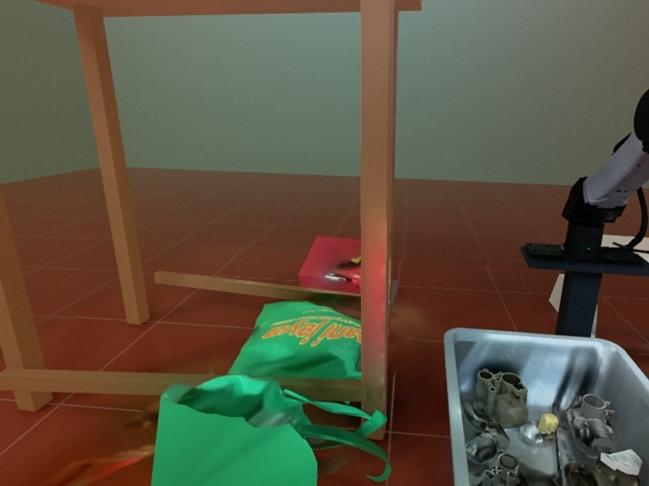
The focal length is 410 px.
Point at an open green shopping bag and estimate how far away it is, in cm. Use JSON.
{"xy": [220, 430], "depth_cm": 46.1}
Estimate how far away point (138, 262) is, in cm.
101.1
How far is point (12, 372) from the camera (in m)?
0.676
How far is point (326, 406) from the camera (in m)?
0.623
